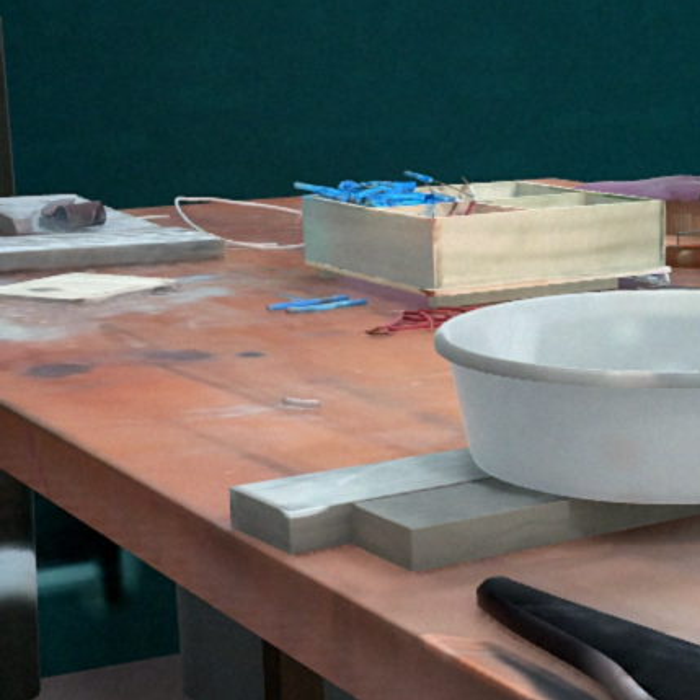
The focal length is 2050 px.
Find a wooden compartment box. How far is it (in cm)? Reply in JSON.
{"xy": [532, 227], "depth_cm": 132.8}
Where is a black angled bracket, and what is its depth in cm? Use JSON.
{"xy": [617, 658], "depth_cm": 60.4}
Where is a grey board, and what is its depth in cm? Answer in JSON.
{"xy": [284, 505], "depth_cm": 75.5}
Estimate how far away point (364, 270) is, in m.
1.369
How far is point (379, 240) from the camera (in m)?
1.347
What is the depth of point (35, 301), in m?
1.346
